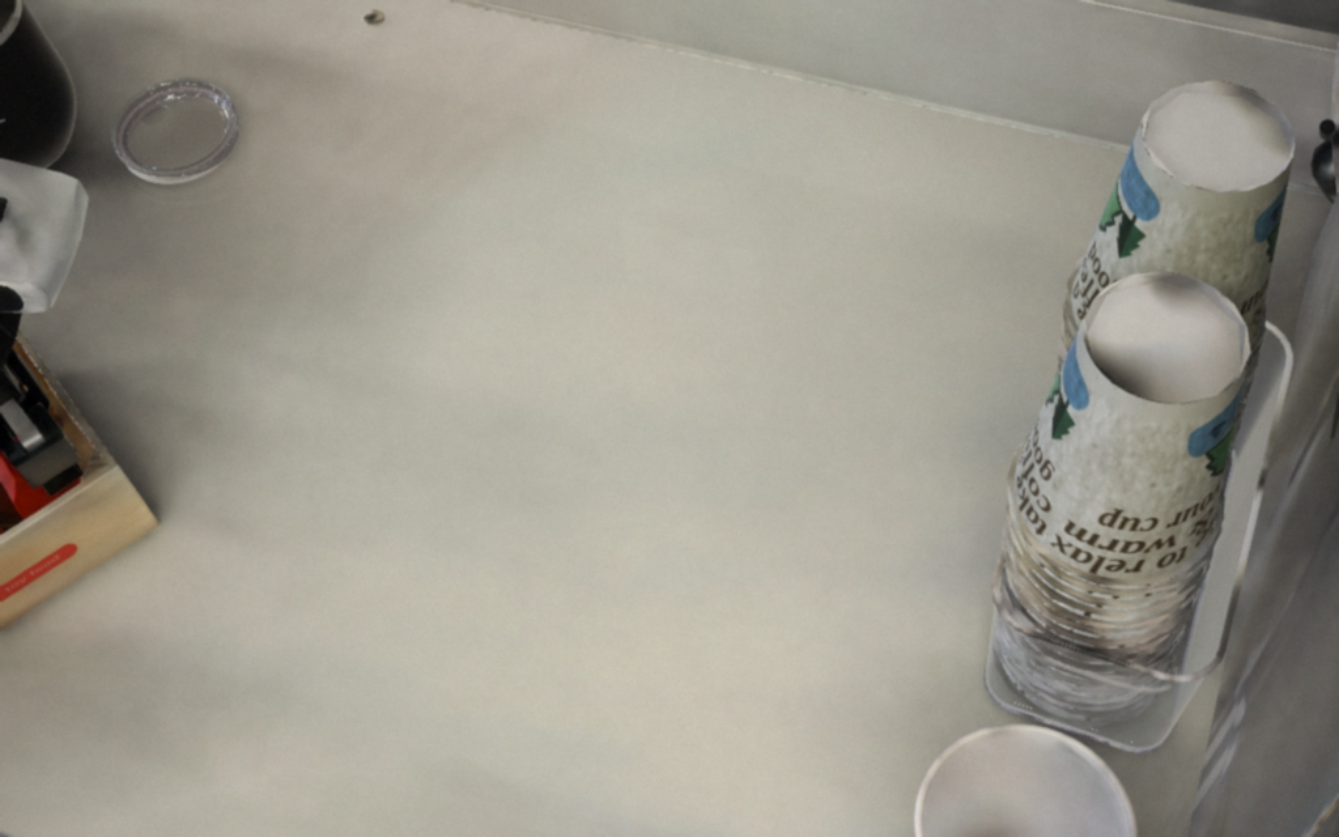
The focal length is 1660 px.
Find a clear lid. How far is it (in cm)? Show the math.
Position in the image: (205, 132)
Edges: (120, 158), (232, 102)
Span in pixels = √((232 - 120)² + (158 - 102)²) = 125 px
Actual span ≈ 7.8 cm
Depth = focal length · actual span / span in pixels = 1660 · 7.8 / 125 = 103.6 cm
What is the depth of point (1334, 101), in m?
0.883
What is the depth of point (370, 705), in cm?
84.4
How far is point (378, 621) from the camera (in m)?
0.869
